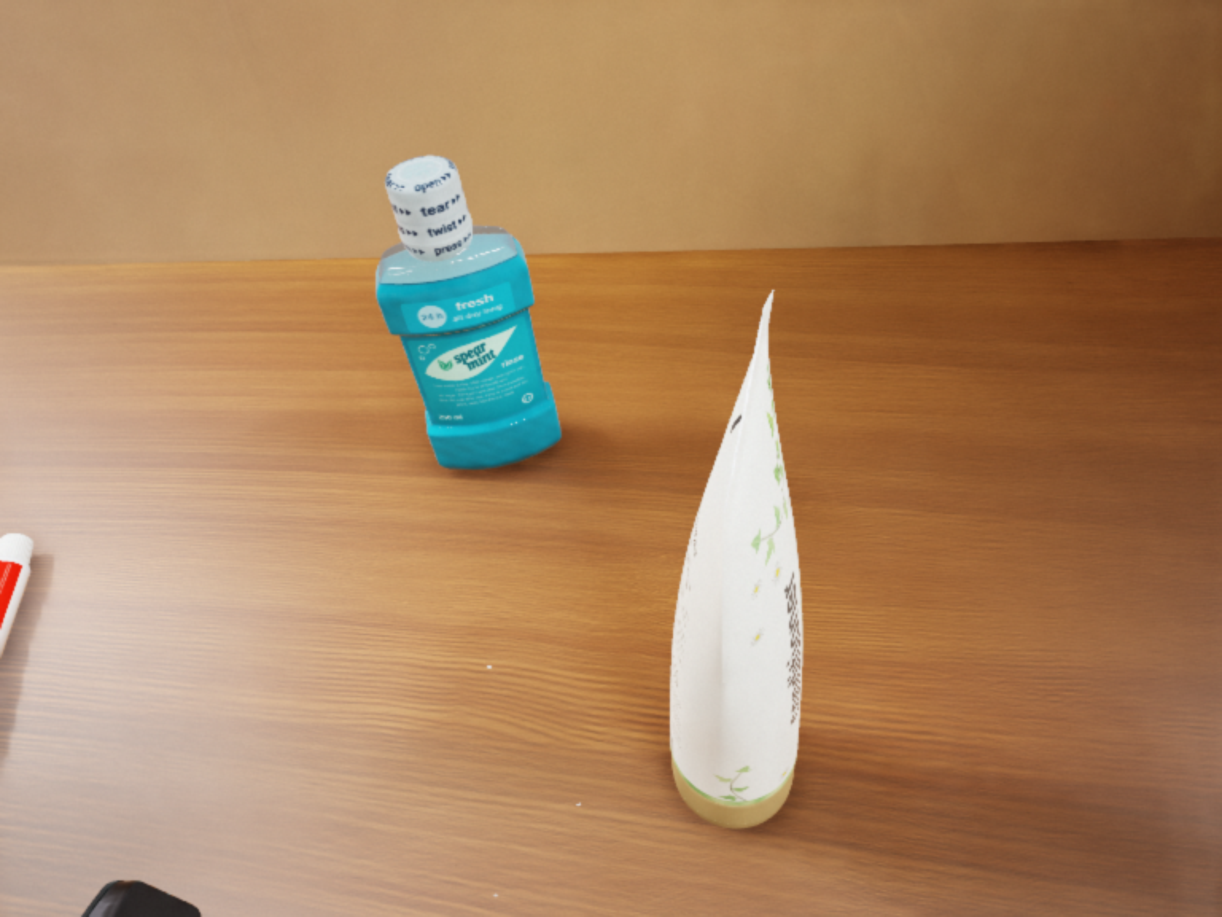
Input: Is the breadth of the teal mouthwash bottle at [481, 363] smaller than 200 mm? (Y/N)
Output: Y.
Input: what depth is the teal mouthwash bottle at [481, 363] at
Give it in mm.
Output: About 404 mm.
